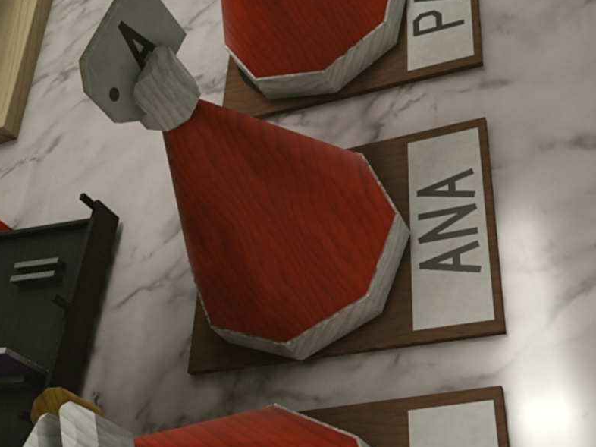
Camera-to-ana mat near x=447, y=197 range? It's 39.5 centimetres away.
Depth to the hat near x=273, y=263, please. Depth: 35.0 centimetres.
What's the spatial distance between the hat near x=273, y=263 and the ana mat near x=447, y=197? 9.8 centimetres or so.
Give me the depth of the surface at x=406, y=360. Depth: 36.5 centimetres.
